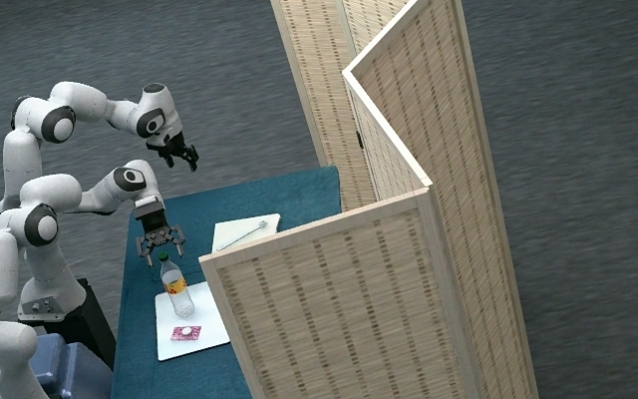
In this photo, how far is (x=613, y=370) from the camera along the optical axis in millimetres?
4567

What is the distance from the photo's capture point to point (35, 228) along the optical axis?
371.9 cm

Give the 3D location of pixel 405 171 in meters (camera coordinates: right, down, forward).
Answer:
(0.188, -0.062, 2.954)

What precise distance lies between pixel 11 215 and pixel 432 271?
1.390 m

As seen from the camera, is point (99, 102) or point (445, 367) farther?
point (99, 102)

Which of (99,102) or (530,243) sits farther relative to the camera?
(530,243)

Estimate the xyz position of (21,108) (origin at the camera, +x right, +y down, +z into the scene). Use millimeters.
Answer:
(-877, -269, 4005)

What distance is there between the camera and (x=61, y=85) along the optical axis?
158.61 inches

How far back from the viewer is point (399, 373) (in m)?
3.104

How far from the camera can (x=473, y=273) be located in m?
3.949

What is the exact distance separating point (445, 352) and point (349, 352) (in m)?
0.227

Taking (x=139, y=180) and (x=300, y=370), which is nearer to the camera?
(x=300, y=370)

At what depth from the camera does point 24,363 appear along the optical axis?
146.31 inches

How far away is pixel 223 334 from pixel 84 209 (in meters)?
0.560

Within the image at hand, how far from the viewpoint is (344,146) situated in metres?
5.041

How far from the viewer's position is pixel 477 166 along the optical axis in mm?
3825

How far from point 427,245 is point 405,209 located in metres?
0.127

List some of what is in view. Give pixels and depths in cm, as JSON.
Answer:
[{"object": "clear plastic bottle", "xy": [185, 304], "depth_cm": 409.8}, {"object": "pink patterned card", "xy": [195, 329], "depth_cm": 408.0}]
